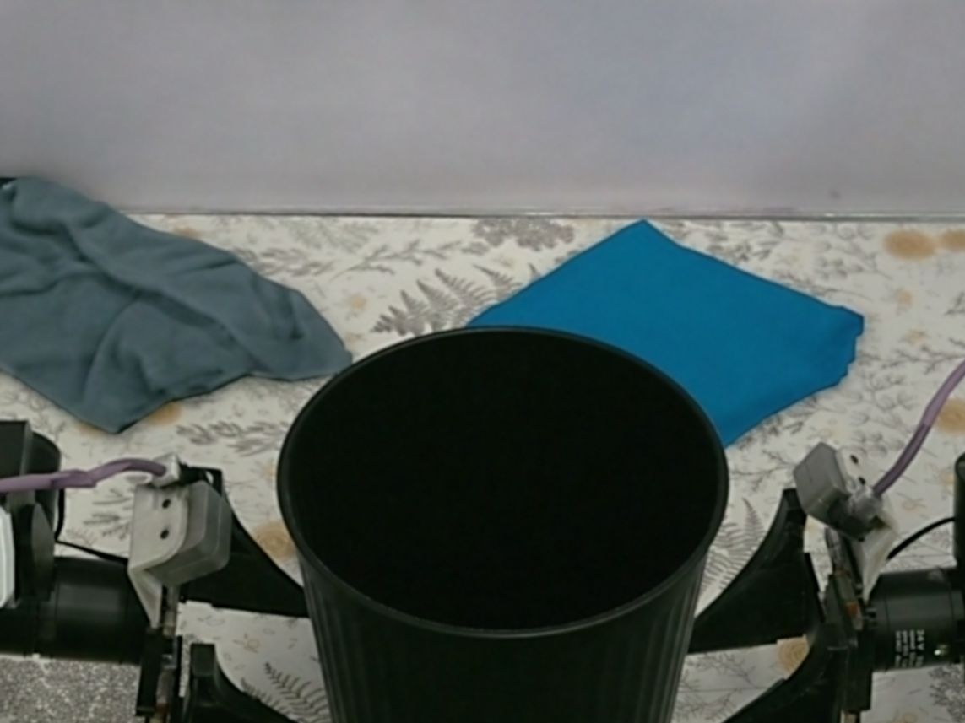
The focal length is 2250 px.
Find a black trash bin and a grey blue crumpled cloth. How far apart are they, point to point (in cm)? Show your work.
Black trash bin: at (535, 659), depth ≈ 111.4 cm
Grey blue crumpled cloth: at (193, 307), depth ≈ 167.2 cm
Gap across the image ≈ 34.5 cm
Depth gap = 167.2 - 111.4 = 55.8 cm
Distance = √(gap across the image² + depth gap²) = √(34.5² + 55.8²) = 65.6 cm
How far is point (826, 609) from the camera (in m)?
1.253
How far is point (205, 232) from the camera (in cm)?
175.8
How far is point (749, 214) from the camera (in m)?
1.813
